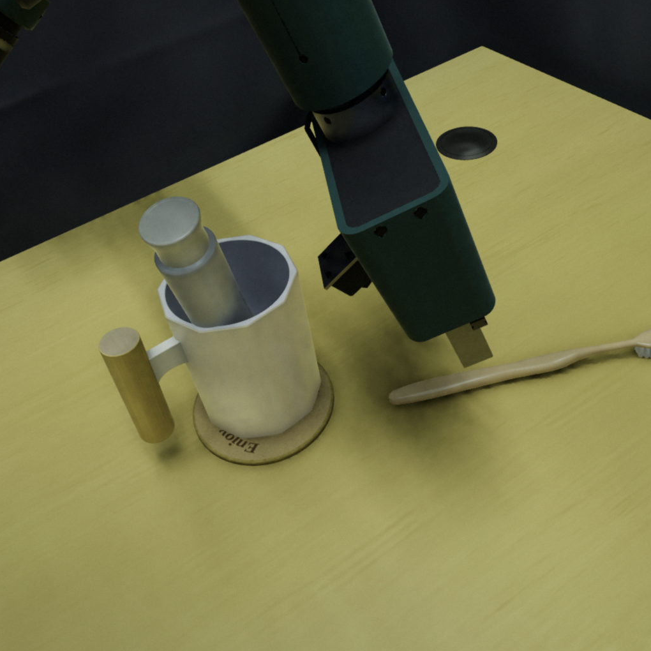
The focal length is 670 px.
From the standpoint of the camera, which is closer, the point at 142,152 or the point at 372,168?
the point at 372,168

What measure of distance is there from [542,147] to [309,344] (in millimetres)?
350

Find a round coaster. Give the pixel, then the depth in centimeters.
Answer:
(274, 447), 43.6 centimeters

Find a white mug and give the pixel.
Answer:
[238, 374]

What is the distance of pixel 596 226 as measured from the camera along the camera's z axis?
1.800 feet

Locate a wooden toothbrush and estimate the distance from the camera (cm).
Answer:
(644, 350), 44.9 cm

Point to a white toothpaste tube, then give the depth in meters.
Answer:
(202, 290), 0.344 meters

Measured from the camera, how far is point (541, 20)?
2.485ft

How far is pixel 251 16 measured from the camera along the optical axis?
0.831ft

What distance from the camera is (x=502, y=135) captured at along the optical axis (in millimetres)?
658

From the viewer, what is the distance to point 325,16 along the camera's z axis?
246 millimetres

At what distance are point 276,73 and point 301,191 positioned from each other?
21.99 inches

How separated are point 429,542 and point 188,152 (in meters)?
0.852

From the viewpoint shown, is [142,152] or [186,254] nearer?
[186,254]

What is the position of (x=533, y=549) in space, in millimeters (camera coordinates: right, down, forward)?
(116, 125, 373)

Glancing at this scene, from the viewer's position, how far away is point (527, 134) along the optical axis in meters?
0.653

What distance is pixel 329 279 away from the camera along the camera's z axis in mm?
352

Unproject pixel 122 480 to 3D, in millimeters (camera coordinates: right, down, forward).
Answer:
(-133, 102, 439)

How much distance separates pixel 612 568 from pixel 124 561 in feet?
0.912

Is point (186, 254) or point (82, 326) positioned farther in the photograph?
point (82, 326)

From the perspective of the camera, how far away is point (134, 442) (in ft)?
1.507
